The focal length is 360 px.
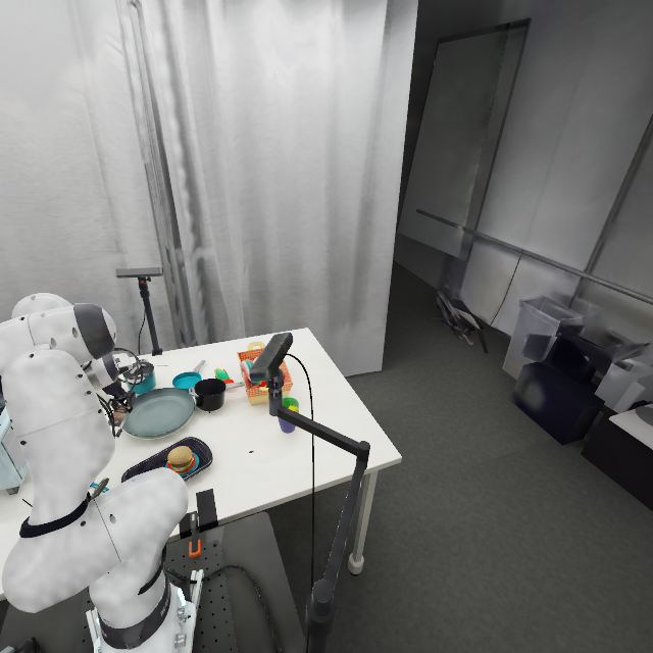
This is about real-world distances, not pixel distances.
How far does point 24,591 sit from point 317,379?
1157 millimetres

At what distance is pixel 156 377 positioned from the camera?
4.998ft

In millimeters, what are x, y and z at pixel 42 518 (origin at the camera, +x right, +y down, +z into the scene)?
(-396, 268, 506)

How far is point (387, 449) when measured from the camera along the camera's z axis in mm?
1257

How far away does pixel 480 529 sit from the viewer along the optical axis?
1.839 meters

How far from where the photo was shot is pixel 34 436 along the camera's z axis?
506 millimetres

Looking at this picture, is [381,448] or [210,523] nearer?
[210,523]

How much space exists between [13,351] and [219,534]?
0.691 m

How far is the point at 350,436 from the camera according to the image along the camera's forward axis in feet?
4.266

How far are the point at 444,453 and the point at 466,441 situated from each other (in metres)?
0.206

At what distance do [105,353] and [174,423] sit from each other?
729mm

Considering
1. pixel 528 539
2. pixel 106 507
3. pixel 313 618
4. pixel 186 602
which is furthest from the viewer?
pixel 528 539

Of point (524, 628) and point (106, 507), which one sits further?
point (524, 628)

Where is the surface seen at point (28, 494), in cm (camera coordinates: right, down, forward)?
(-85.8, 48.2, 104.3)

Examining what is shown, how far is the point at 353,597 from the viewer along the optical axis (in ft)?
5.078

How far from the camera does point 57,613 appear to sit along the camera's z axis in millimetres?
804

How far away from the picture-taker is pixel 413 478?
207.9 centimetres
